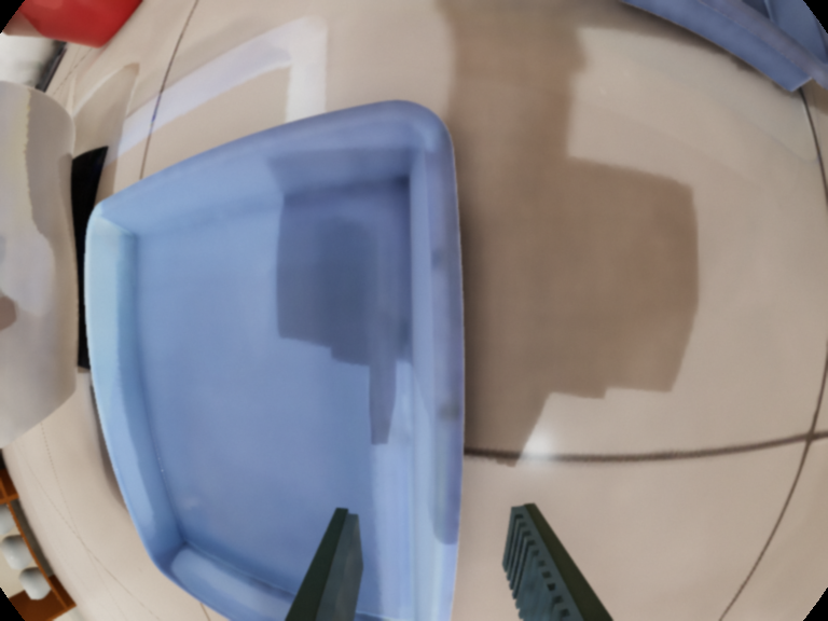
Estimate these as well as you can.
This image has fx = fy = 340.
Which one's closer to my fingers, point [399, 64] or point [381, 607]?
point [381, 607]
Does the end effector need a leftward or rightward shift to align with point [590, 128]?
right
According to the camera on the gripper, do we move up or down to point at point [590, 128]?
up
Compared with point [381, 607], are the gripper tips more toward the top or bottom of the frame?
top
